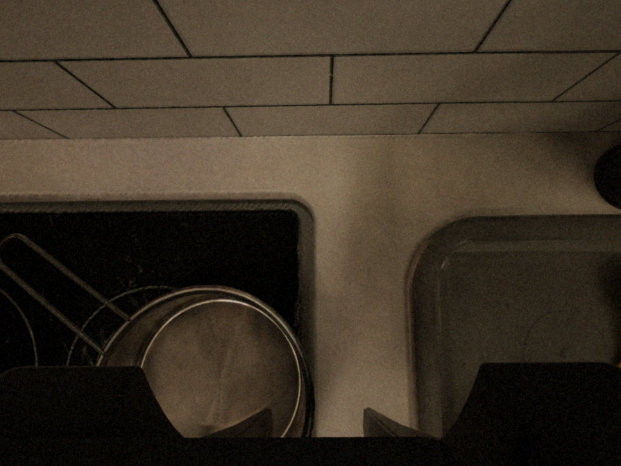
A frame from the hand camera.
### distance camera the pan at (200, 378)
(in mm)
176 mm.

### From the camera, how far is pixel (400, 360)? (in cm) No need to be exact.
18 cm.

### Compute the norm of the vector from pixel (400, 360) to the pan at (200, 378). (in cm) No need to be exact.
10 cm.

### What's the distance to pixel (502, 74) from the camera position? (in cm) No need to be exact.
13 cm.

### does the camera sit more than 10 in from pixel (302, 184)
No.

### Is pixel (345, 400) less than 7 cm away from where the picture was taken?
No.

